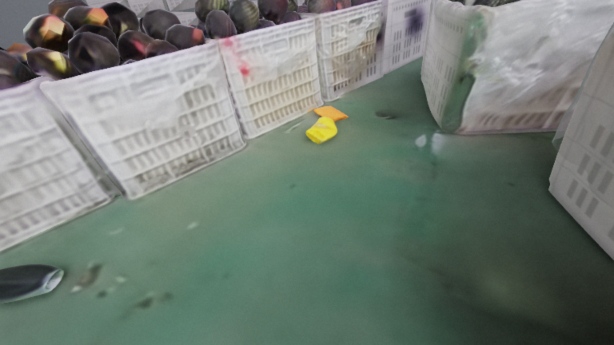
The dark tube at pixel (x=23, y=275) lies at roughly 45.3 centimeters from the camera.
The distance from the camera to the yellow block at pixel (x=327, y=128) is 75.7 centimeters.
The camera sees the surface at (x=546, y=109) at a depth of 61.9 centimeters.
